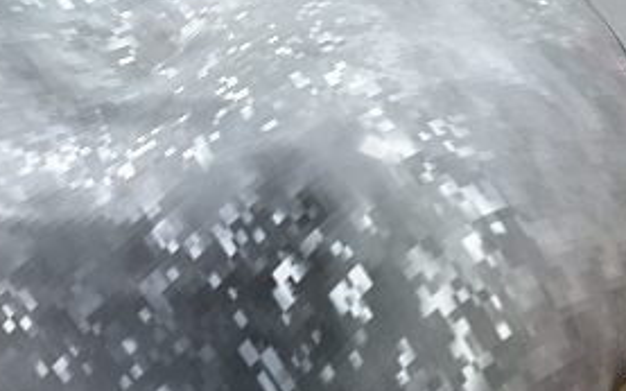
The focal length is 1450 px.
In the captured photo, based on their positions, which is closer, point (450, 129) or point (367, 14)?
point (450, 129)

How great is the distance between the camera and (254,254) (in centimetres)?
16.3

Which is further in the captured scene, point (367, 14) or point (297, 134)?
point (367, 14)

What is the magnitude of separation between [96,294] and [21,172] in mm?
18

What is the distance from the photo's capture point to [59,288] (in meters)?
0.17

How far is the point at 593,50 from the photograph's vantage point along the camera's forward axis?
0.21 metres

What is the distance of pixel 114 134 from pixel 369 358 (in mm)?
44

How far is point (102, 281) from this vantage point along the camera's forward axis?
0.547ft

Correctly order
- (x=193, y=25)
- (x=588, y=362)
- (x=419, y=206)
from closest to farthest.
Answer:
(x=419, y=206) < (x=588, y=362) < (x=193, y=25)

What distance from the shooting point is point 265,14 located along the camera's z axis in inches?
7.84

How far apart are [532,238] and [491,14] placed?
45 millimetres

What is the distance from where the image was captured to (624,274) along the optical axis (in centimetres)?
19.2

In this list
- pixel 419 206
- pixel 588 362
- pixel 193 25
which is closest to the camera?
pixel 419 206

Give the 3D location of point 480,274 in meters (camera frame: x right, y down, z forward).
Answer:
(0.018, 0.009, 0.160)

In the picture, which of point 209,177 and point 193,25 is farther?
point 193,25

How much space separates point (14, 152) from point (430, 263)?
0.05 metres

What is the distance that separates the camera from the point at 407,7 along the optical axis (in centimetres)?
19.3

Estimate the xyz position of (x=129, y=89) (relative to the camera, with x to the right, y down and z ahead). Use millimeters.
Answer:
(-26, -15, 204)

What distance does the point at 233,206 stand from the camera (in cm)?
16.1

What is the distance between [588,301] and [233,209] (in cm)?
4.7

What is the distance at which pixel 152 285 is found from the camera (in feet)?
0.55

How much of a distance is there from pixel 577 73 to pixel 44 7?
0.08 m

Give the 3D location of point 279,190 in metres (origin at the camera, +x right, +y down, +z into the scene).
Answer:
(-0.004, -0.001, 0.159)
